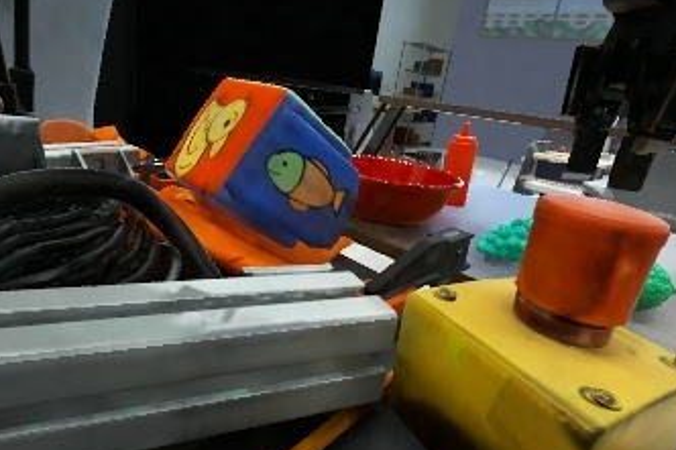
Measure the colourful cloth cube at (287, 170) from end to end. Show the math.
Real size ≈ 12.1 cm
Opposite edges: (197, 113), (352, 211)
Size in the image = √((352 - 197)² + (211 - 113)²) = 183 px
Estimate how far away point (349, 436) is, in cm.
16.1
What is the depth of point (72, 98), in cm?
78.0
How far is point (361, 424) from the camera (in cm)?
16.8
